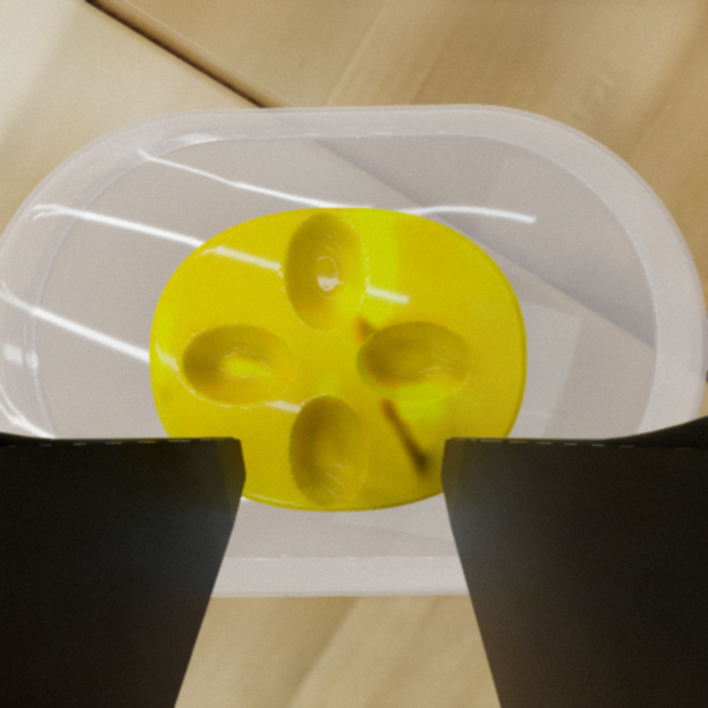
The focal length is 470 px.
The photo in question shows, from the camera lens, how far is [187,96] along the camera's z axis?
178 millimetres

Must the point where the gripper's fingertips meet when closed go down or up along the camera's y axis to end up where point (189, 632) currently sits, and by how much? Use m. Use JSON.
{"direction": "down", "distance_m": 0.022}

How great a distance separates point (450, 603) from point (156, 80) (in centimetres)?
23.1

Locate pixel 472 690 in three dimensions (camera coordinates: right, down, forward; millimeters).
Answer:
(48, 135, 190)

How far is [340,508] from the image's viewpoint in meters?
0.135

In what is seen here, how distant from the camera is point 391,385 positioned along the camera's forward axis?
0.437 ft

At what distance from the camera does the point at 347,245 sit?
0.133 meters

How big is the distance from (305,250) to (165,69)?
0.345 feet

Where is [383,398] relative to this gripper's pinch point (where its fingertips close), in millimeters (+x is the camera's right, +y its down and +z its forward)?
(10, -10, 24)

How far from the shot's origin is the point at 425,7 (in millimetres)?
174

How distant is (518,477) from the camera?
0.061 meters

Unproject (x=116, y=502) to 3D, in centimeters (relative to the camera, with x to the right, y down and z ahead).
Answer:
(-2.6, 1.7, 5.3)

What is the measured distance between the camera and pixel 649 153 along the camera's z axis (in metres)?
0.176

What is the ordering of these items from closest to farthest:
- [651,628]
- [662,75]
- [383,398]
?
1. [651,628]
2. [383,398]
3. [662,75]

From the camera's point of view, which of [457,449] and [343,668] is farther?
[343,668]

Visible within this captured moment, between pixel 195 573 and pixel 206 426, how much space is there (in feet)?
0.196

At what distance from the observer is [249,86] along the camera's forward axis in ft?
0.584

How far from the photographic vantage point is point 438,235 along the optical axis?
0.427 feet

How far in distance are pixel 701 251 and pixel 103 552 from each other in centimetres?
21.2

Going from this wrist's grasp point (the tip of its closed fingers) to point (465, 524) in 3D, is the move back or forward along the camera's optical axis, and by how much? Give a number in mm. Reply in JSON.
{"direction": "back", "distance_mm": 20}

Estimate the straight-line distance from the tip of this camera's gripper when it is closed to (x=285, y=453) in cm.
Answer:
3.1

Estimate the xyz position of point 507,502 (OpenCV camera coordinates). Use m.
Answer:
(0.021, 0.020, 0.065)

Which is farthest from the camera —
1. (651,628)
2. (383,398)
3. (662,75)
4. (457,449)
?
(662,75)

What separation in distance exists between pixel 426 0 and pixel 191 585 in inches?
7.91

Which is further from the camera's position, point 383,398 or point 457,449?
point 383,398
